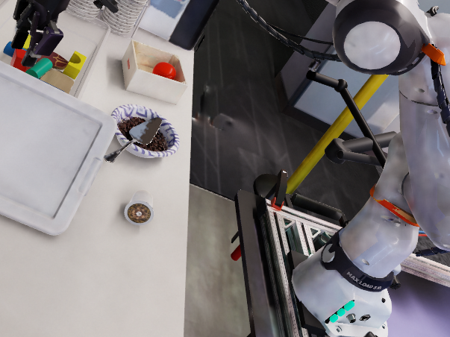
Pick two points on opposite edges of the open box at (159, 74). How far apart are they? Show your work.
Physical span ≈ 17.5 cm
Opposite edges: (122, 62), (188, 84)
Span in pixels = √((188 − 122)² + (84 − 62)²) = 70 px
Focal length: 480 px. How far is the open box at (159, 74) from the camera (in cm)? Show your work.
Depth = focal length × physical span / span in pixels = 480 × 17.5 / 70 = 120.0 cm
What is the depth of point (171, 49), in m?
1.384
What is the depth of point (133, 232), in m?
0.794
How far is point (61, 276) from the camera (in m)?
0.670
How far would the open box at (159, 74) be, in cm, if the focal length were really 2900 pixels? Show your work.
Depth = focal length × physical span / span in pixels = 2900 × 17.5 / 70 = 725.0 cm
